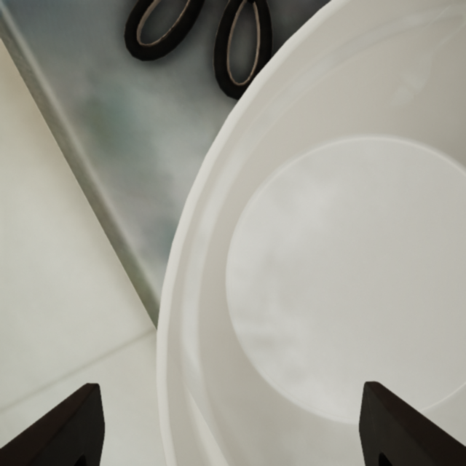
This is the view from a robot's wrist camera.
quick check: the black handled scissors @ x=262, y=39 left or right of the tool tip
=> right
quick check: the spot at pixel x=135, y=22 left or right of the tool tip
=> left
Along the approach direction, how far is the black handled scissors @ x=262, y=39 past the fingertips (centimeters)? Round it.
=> 30
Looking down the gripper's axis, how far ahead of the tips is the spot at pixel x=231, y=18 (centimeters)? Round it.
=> 30
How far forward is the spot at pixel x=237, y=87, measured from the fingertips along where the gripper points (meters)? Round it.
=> 0.28
